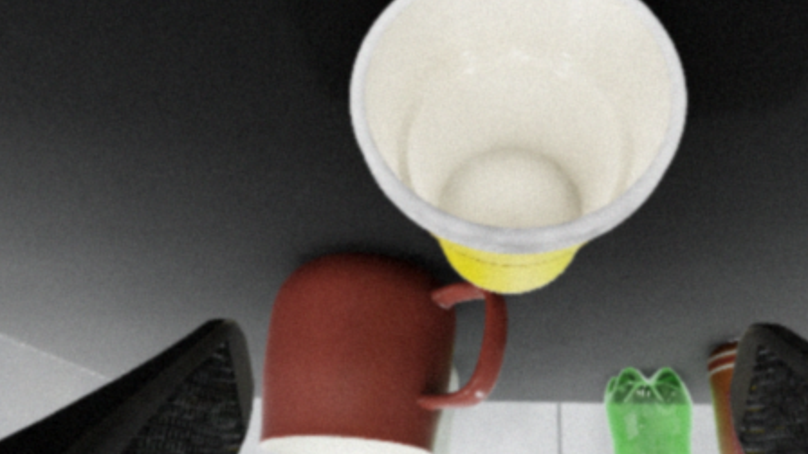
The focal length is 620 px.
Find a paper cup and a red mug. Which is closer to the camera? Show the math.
Paper cup: pixel (439, 99), depth: about 17.6 cm
Red mug: pixel (336, 348), depth: about 26.2 cm
Depths: 17.6 < 26.2
Answer: paper cup
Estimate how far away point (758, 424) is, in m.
0.11
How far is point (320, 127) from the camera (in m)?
0.21
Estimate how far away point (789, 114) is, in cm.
20.0
